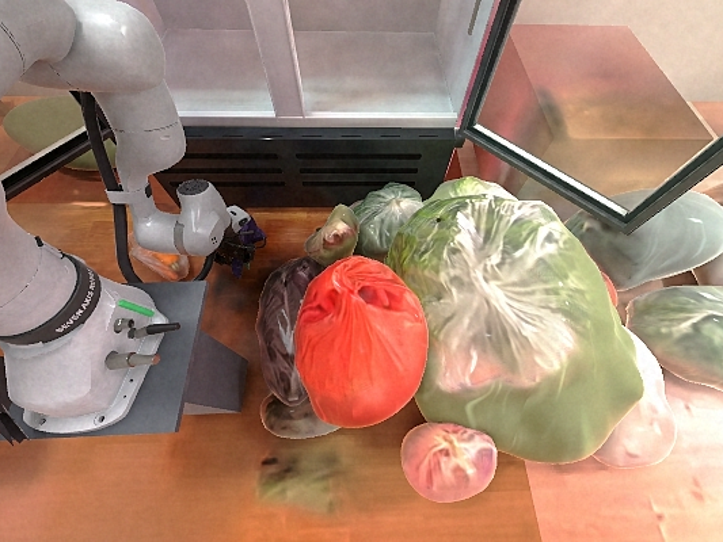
Prompt: the spot at pixel column 114, row 359 or the large green bag at pixel column 509, row 370 nearer to camera
Reply in plain English.
Response: the spot at pixel column 114, row 359

Prompt: Tell me how far into the scene the red plastic bag at pixel column 347, row 320 sits, measured from the camera. In mm, please. Reply in plain English.
Response: I'd say 600mm.

Prompt: What's the straight distance from the small pink bag at pixel column 432, row 449 over to the large green bag at pixel column 509, row 370? In mm, please. Reply in plain English.
Response: The distance is about 215mm.

Prompt: closer to camera: the small vegetable bag at pixel column 333, row 236 or the spot at pixel column 52, row 306? Reply in plain English.
Response: the spot at pixel column 52, row 306

Prompt: How far is the small pink bag at pixel column 432, row 449 from me, looking through this camera? In mm, please. Reply in plain English.
Response: 607mm or so.

Prompt: Which is the far one, the spot at pixel column 554, row 428 or the spot at pixel column 242, row 499? Reply in plain English.
Response: The spot at pixel column 242, row 499 is further away.

